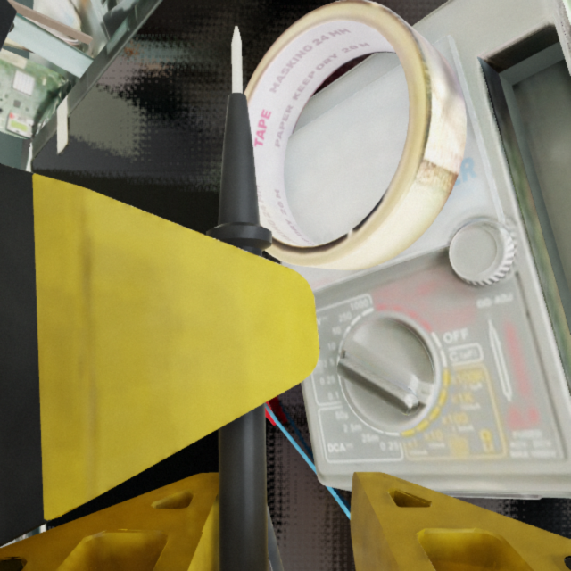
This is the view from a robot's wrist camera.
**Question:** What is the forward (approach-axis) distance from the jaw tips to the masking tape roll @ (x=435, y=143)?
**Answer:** 83 mm

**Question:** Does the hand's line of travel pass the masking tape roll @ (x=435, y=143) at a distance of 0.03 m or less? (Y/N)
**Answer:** N

